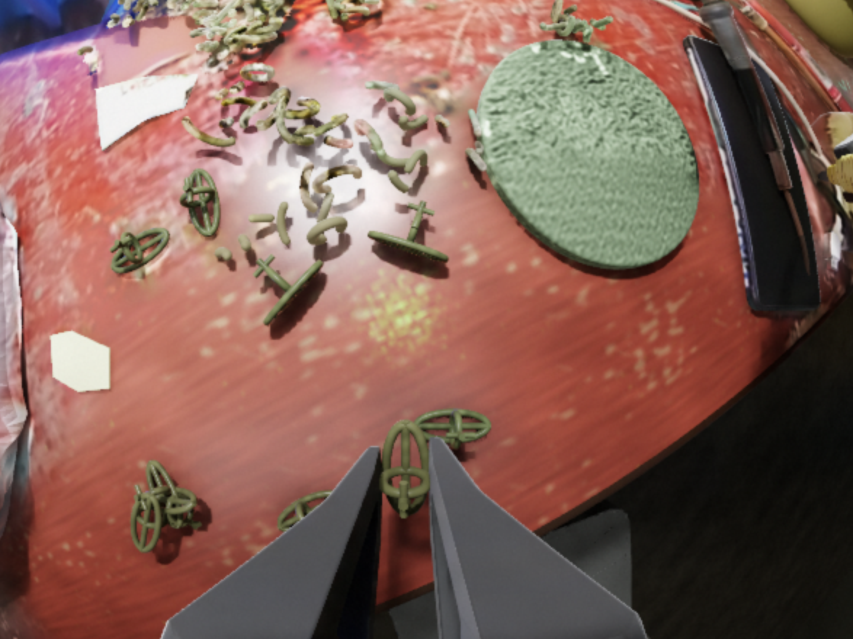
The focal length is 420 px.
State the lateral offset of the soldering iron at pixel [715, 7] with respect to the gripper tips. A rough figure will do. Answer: Right by 17 centimeters.
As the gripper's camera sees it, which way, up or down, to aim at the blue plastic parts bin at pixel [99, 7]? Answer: Up.
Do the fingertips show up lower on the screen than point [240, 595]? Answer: No.
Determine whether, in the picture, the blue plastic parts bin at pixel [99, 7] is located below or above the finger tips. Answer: Above.
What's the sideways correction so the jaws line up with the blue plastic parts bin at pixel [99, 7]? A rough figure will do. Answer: Left by 15 centimeters.
